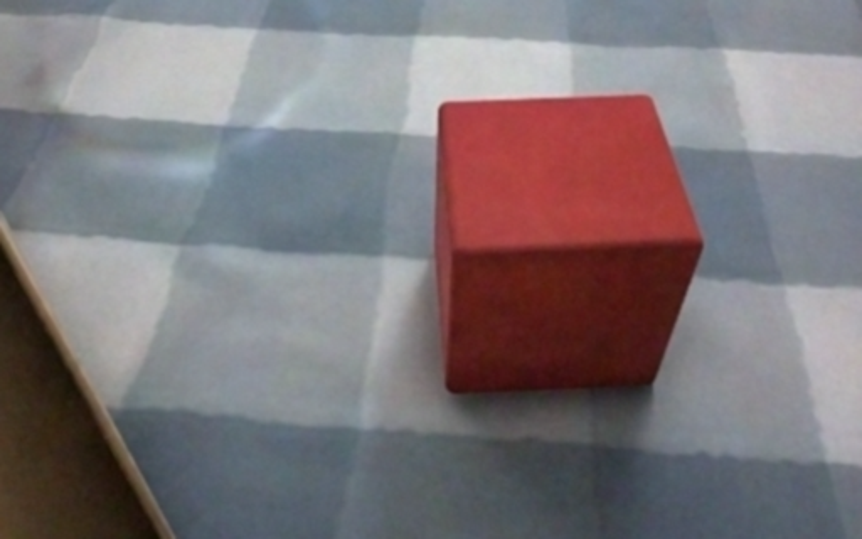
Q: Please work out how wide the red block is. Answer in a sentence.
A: The breadth of the red block is about 2.4 inches.
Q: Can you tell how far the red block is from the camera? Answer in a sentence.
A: The scene depth at the red block is 7.2 inches.
